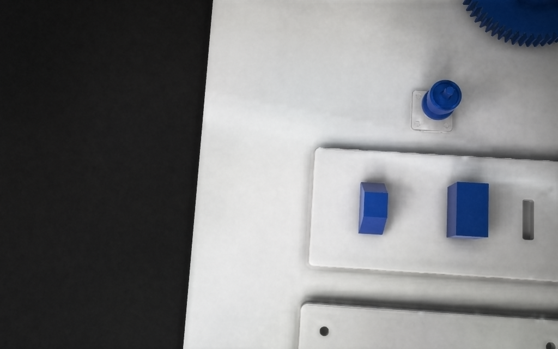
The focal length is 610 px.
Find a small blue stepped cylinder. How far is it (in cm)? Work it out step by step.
Position in the image: (442, 98)
Edge pixels: (426, 115), (457, 84)
Apparent span = sqrt((457 - 426)^2 + (115 - 84)^2) = 44 px
True span: about 1.8 cm
Depth = focal length * true span / apparent span = 610 * 1.8 / 44 = 25.0 cm
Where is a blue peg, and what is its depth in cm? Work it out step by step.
Position in the image: (374, 201)
Edge pixels: (372, 234), (374, 182)
Apparent span = sqrt((374 - 372)^2 + (234 - 182)^2) = 52 px
True span: about 2.1 cm
Depth = focal length * true span / apparent span = 610 * 2.1 / 52 = 24.6 cm
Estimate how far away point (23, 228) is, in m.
0.274
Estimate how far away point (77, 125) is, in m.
0.281
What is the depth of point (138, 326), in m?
0.266
